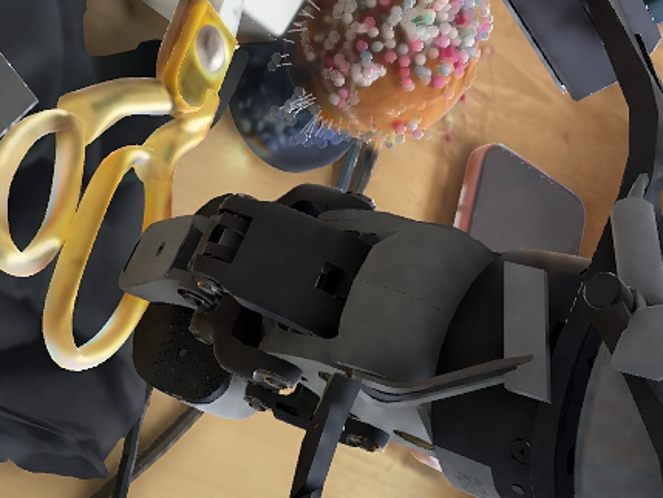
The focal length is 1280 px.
The Euclidean distance from the spot at column 563, row 443 to the pincushion at column 351, row 44 measures 27.6 cm.
The Euclidean distance from the cable at column 187, row 419 to the spot at column 391, row 289 measures 26.5 cm.
The Euclidean distance from the spot at column 625, row 34 to the gold handled scissors at column 184, row 84 measures 14.0 cm.
The Euclidean distance from the spot at column 268, row 211 to the spot at column 261, row 409 measures 7.2 cm.
